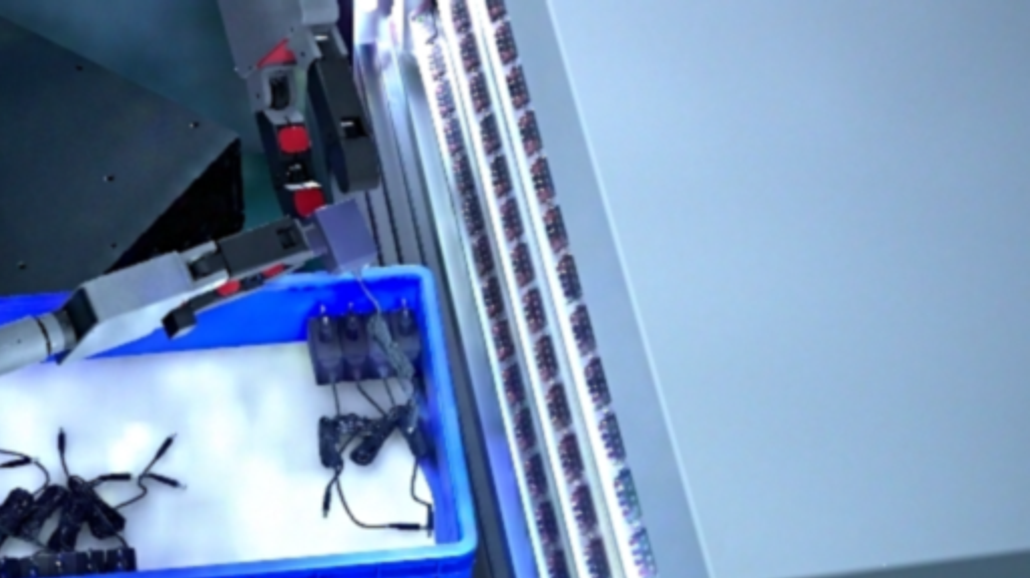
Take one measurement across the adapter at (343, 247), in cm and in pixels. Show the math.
Actual span ≈ 8.6 cm
Edge pixels: (326, 207), (357, 280)
Apparent span = √((357 - 326)² + (280 - 207)²) = 79 px
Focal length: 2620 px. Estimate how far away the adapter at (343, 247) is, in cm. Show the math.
Distance = focal length · actual span / apparent span = 2620 · 8.6 / 79 = 285.2 cm
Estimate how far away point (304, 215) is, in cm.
287.3
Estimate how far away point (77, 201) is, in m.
3.461
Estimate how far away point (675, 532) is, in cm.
165.8
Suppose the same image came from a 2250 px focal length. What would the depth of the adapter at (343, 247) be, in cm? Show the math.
Distance = focal length · actual span / apparent span = 2250 · 8.6 / 79 = 244.9 cm
